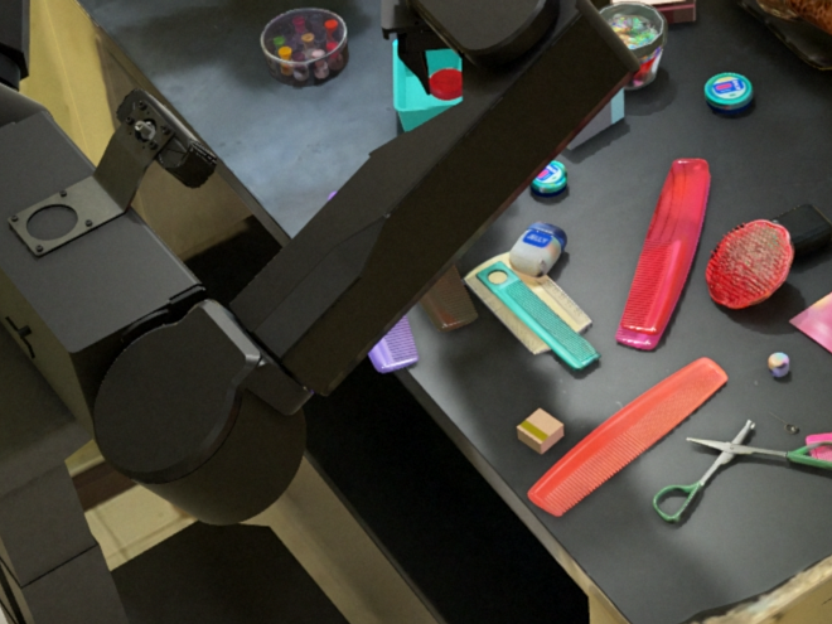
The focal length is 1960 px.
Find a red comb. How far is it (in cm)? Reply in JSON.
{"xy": [682, 233], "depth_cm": 172.4}
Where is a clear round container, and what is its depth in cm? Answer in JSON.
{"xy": [299, 75], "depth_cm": 190.5}
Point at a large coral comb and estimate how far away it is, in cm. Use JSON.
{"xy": [668, 405], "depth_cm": 160.8}
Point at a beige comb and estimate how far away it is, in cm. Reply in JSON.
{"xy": [560, 301], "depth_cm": 169.6}
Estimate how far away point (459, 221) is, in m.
1.393
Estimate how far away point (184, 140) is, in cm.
148.0
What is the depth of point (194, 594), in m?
2.248
